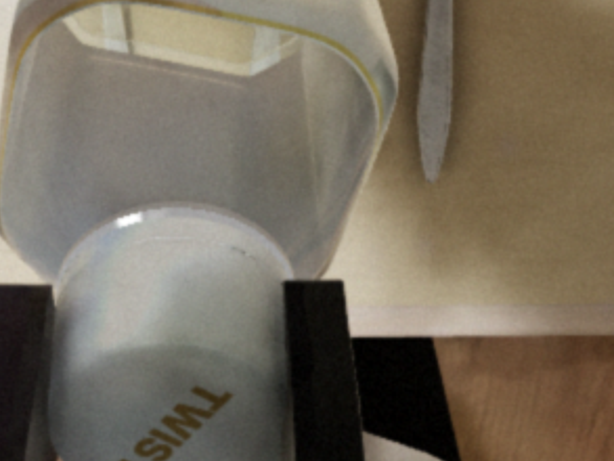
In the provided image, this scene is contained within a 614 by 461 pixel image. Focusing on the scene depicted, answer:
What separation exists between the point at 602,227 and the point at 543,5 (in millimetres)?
98

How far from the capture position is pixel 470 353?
1.53 metres

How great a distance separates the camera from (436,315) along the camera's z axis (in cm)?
46.8

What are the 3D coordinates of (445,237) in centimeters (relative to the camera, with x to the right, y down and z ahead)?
(5.2, 0.3, 44.4)

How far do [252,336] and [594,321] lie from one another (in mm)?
364

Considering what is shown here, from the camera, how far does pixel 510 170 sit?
1.401ft

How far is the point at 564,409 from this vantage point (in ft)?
5.24

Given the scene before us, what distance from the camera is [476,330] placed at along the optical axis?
0.48m

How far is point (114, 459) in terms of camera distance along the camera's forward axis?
13.9 cm

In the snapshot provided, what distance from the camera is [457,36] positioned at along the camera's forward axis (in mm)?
393

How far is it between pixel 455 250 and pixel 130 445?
32.0 centimetres

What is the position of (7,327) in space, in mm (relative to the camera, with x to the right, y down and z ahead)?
(-35, 12, 135)

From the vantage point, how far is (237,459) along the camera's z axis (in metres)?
0.14
